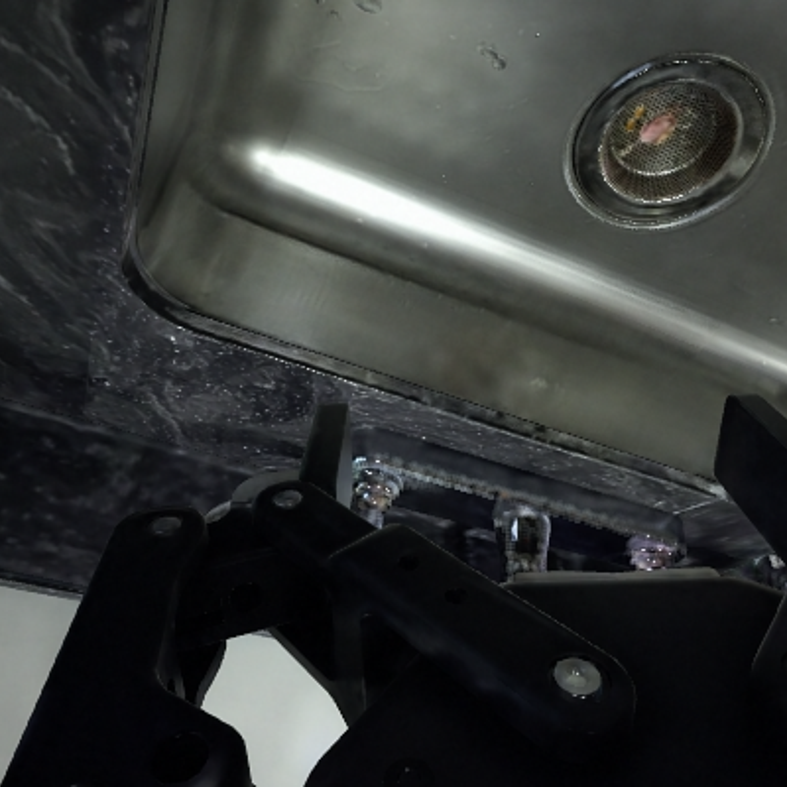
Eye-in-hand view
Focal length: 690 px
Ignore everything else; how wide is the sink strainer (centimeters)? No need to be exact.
About 11 centimetres.
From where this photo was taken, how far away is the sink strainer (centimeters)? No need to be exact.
About 45 centimetres.
